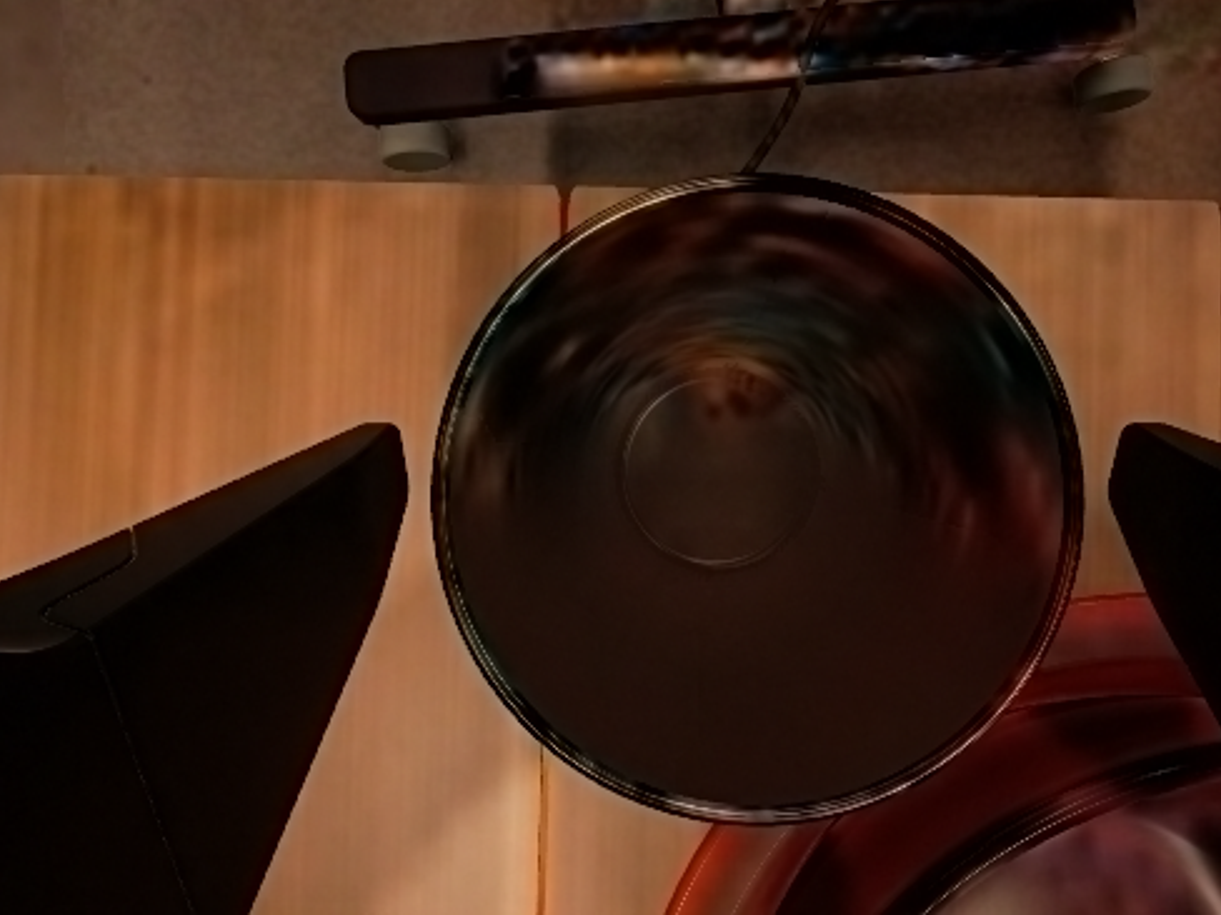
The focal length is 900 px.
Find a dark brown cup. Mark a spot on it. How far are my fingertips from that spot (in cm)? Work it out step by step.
Where the fingertips would meet: pixel (755, 464), depth ≈ 11.0 cm
Dark brown cup: pixel (821, 483), depth ≈ 19.5 cm
Forward = object depth − fingertip depth = 19.5 − 11.0 = 8.5 cm
Right of the fingertips ≈ 2.4 cm
Down from the fingertips ≈ 0.9 cm
Straight-line distance = √(forward² + right² + down²) = √(8.5² + 2.4² + 0.9²) = 8.9 cm
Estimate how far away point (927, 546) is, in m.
0.139
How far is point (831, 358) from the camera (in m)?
0.161
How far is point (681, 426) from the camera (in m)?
0.200
